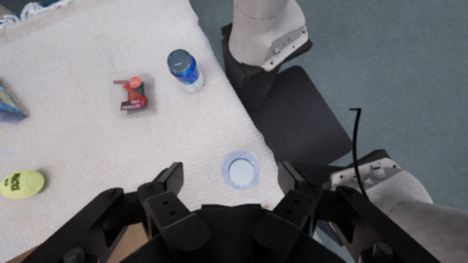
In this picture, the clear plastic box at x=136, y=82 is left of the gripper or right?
left
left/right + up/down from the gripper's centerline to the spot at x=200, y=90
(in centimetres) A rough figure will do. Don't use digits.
eight centimetres to the left, nine centimetres up
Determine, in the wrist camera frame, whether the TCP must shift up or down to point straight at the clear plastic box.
up
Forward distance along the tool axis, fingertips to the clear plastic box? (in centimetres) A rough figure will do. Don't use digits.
twenty-nine centimetres
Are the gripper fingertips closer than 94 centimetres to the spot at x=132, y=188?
yep
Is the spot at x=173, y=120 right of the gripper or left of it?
left
